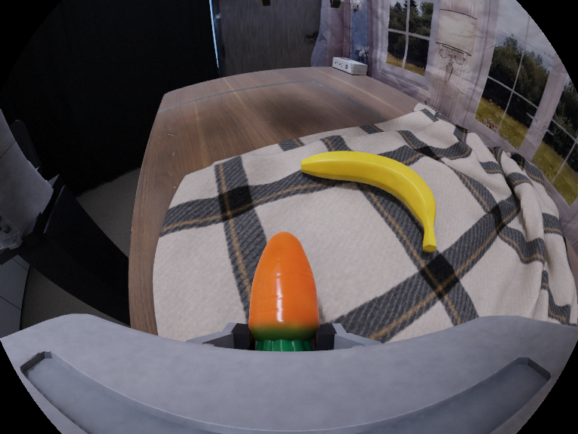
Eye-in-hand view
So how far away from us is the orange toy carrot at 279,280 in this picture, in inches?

4.1 in

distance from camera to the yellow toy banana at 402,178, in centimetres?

20.7 cm

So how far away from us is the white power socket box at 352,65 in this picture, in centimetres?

62.5 cm

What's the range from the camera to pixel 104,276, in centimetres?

36.9 cm

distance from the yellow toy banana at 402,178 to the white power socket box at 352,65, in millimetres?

666 mm

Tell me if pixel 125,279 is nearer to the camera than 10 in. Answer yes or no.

no

